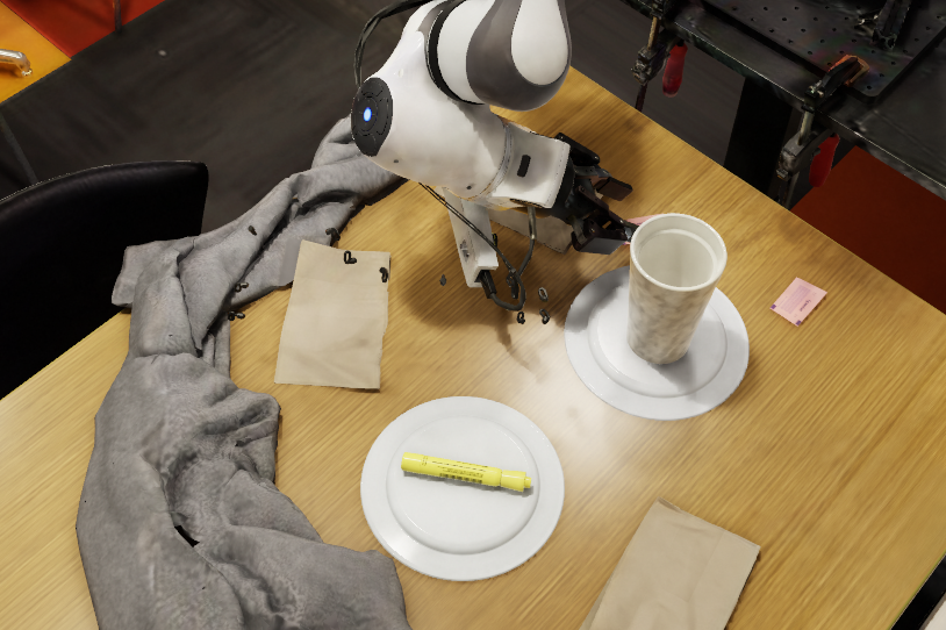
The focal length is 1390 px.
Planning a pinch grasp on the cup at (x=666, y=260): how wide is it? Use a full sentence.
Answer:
To fit around the cup at (x=666, y=260), the fingers should spread 8 cm.
